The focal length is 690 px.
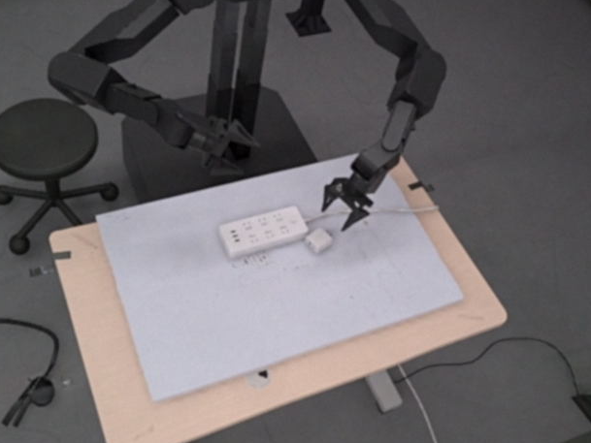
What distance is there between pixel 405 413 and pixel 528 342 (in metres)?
0.55

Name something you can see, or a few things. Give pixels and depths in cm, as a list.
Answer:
- white power strip (279, 233): 174.2 cm

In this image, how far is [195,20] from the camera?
3.18 meters

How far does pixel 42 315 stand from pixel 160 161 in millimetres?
626

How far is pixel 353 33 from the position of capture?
3.31 metres

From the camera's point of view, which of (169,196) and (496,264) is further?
(496,264)

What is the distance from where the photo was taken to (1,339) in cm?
213.6

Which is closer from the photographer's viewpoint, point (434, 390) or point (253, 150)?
point (434, 390)

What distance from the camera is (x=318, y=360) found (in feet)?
5.25

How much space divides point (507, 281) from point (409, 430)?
726mm

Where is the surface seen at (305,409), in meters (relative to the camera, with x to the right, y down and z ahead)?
(0.029, 0.581, 2.162)

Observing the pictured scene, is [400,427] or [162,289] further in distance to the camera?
[400,427]

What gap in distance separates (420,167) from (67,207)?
4.586 ft

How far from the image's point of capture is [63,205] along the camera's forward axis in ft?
7.70

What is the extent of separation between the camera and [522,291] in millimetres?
2561

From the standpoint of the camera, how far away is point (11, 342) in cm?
213.5

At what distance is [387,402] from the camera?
2127mm

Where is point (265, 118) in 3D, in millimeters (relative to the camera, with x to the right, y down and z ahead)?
(-111, -378, 2530)
